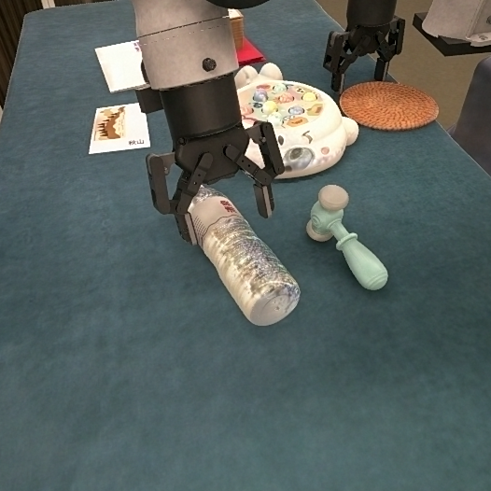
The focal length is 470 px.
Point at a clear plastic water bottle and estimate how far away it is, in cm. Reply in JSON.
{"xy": [234, 236], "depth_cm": 51.1}
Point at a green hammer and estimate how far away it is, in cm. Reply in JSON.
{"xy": [318, 225], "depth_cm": 55.1}
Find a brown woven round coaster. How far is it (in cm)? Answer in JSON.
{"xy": [374, 103], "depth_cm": 79.7}
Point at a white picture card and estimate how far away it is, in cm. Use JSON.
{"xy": [130, 131], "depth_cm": 77.5}
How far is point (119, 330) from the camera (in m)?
0.504
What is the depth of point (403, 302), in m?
0.512
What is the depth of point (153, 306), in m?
0.524
